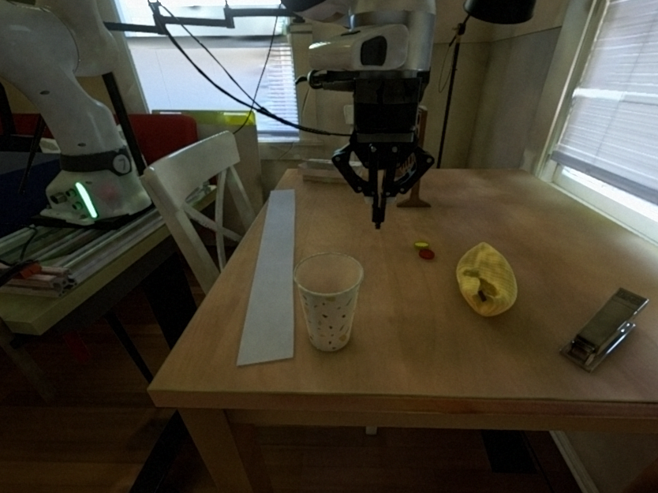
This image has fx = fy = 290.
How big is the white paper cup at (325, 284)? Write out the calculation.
Physical size: about 12.7 cm
Edge pixels: (312, 343), (333, 252)
Size in pixels = sqrt((333 - 312)^2 + (343 - 252)^2) = 93 px
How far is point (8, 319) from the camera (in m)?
0.460
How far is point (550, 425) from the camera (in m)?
0.394
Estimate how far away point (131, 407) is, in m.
1.062
